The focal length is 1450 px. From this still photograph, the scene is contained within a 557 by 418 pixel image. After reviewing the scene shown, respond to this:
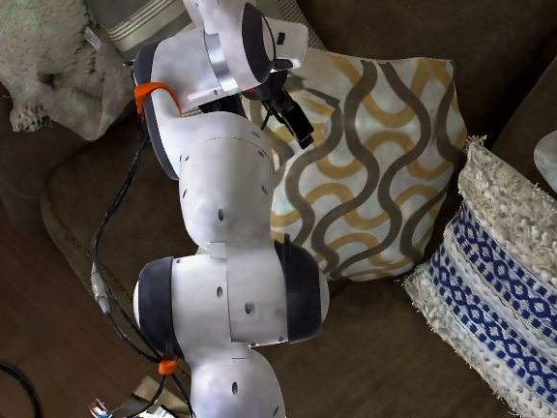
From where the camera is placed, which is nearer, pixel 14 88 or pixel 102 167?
pixel 14 88

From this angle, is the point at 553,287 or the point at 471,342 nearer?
the point at 553,287

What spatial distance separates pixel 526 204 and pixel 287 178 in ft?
1.228

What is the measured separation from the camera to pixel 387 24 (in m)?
2.477

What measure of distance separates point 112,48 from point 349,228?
1.690 feet

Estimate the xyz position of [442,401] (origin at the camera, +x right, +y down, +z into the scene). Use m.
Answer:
(0.285, 0.333, 2.509)

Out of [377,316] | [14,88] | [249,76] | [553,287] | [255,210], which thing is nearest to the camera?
[255,210]

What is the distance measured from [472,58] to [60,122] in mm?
721

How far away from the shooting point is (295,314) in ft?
5.214

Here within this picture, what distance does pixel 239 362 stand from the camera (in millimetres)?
1594

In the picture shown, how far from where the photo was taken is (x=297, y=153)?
226.3 centimetres

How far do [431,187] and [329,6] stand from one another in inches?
15.03

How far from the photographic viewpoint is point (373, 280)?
259.8 cm

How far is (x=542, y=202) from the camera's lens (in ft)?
7.290

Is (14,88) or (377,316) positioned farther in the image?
(377,316)

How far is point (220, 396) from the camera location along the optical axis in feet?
5.173

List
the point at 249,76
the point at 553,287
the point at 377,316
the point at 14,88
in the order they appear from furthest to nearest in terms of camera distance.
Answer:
the point at 377,316
the point at 14,88
the point at 553,287
the point at 249,76

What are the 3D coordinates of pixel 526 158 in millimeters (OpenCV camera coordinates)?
(409, -84, 2381)

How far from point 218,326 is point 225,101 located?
0.476 m

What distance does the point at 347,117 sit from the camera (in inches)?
89.66

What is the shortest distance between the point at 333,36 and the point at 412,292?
1.550ft

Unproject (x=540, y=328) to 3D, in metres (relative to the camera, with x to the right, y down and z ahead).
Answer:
(0.417, 0.190, 2.299)

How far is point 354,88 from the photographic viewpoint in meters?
2.284
